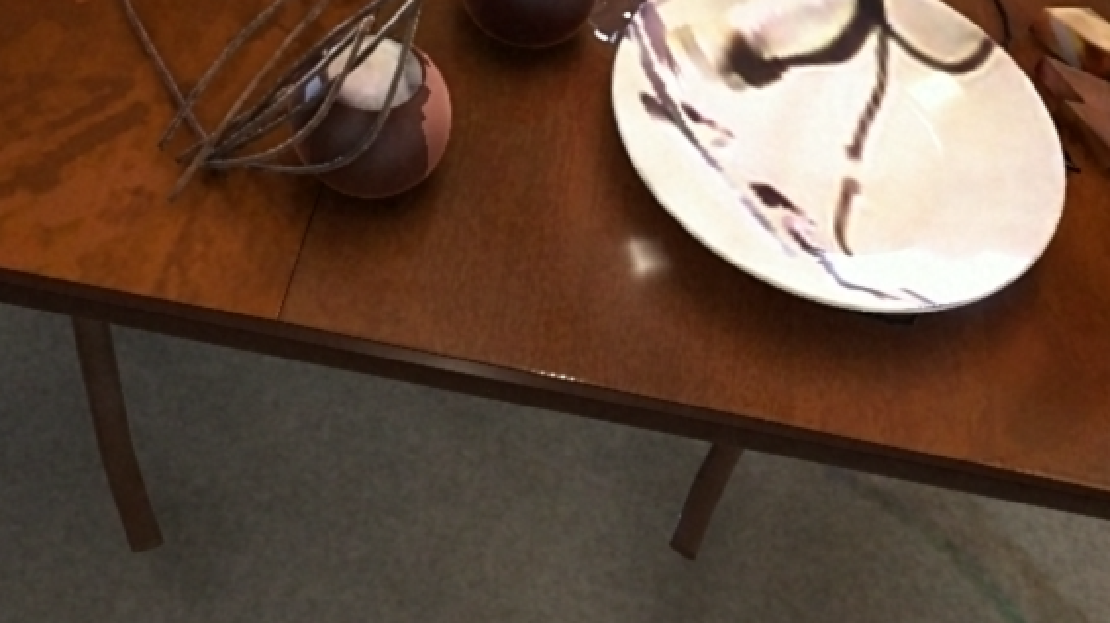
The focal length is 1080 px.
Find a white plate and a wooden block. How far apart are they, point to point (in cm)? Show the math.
White plate: at (828, 112), depth ≈ 55.1 cm
Wooden block: at (1105, 51), depth ≈ 58.3 cm
Difference in the image plane ≈ 16.4 cm
Depth difference = 58.3 − 55.1 = 3.2 cm
Total distance = √(difference in the image plane² + depth difference²) = √(16.4² + 3.2²) = 16.7 cm
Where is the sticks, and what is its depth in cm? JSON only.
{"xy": [355, 36], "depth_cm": 43.0}
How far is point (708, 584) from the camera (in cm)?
122.4
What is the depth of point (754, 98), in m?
0.55
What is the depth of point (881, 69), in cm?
56.8
